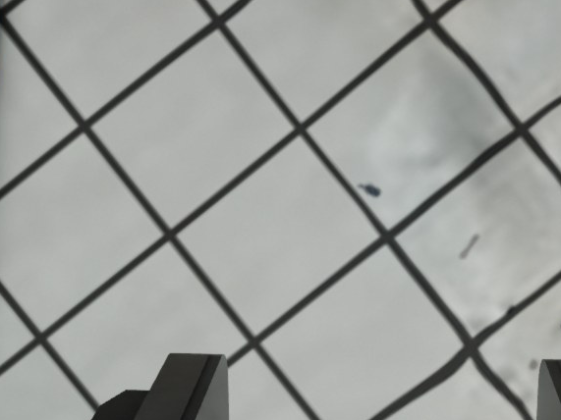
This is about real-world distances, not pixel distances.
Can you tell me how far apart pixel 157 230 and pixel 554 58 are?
0.12 metres

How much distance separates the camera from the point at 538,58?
332 mm

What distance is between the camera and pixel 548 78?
1.091 ft

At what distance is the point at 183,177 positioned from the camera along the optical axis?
34.2 centimetres

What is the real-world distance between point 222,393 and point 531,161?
0.20 metres

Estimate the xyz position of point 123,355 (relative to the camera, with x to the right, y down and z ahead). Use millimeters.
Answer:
(-44, 41, 347)

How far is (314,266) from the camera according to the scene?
1.119 feet

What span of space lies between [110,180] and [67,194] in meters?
0.01

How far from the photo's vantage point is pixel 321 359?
34.3 centimetres

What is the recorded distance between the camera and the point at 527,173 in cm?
33.5

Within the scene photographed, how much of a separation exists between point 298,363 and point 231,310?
0.02m

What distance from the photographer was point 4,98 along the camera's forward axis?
1.128ft

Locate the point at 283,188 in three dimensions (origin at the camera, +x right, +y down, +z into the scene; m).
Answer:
(0.001, -0.006, 0.340)

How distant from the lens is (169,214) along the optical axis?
0.34 metres

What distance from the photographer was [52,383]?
1.144 feet

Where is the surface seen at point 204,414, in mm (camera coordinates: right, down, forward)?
(-9, 23, 139)

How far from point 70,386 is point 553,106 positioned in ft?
0.51
